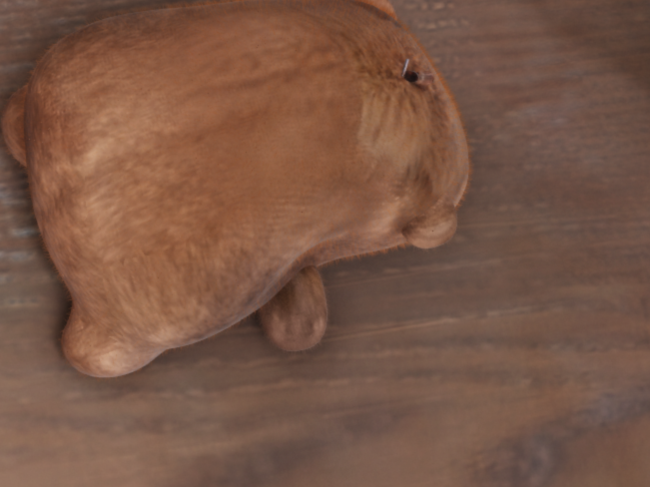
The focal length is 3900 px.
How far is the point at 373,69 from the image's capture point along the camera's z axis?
0.917 metres

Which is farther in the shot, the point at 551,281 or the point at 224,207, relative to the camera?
the point at 551,281

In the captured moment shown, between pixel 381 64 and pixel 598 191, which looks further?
pixel 598 191

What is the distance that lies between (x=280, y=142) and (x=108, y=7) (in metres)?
0.116

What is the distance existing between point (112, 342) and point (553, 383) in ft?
0.375

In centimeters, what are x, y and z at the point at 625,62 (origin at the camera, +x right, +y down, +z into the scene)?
(7.8, -4.7, 101.2)

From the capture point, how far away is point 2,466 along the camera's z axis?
3.133 ft

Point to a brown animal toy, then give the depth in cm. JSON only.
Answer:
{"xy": [314, 152], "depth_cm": 90.8}

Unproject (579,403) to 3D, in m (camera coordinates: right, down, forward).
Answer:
(0.064, 0.040, 0.975)

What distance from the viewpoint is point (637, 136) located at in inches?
39.55

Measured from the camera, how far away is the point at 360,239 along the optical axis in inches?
37.00

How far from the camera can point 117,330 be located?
938 mm

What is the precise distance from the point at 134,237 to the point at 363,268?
0.285ft

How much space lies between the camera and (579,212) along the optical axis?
3.264 feet

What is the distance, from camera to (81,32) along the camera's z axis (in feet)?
3.062

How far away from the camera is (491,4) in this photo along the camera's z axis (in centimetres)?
101.6

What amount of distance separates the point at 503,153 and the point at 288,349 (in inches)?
3.38
